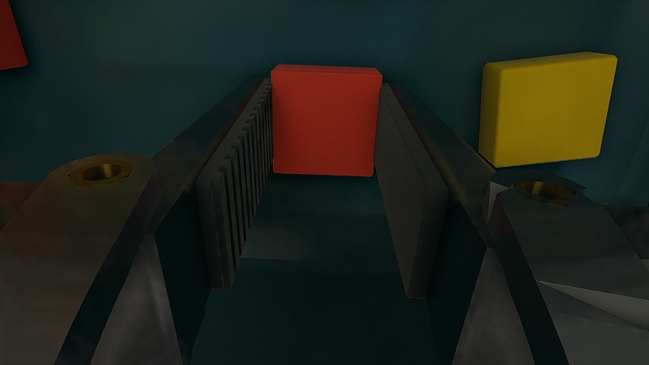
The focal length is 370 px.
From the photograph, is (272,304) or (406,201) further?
(272,304)

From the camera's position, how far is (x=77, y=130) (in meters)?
0.118

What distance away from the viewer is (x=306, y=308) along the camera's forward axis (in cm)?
11.8

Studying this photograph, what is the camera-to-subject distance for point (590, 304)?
0.087 ft

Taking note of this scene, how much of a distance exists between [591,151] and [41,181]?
0.171m

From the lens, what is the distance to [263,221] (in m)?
0.130

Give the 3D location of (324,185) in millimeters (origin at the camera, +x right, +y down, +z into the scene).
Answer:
(0, 1, 125)

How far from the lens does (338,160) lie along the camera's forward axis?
0.353 feet

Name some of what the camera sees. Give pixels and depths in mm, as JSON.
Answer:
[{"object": "yellow block", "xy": [559, 101], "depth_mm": 100}, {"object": "small red block", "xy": [337, 118], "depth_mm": 102}]

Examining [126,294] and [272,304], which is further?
[272,304]

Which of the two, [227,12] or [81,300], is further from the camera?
[227,12]

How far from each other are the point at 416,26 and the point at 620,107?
0.066m

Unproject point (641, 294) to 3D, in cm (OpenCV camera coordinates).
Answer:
(2.3, 0.8, 2.7)

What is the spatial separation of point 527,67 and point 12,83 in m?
0.147

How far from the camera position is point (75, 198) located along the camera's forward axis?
0.035m

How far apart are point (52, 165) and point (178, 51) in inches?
2.32

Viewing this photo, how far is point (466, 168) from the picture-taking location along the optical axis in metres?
0.055

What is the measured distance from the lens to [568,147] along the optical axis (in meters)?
0.105
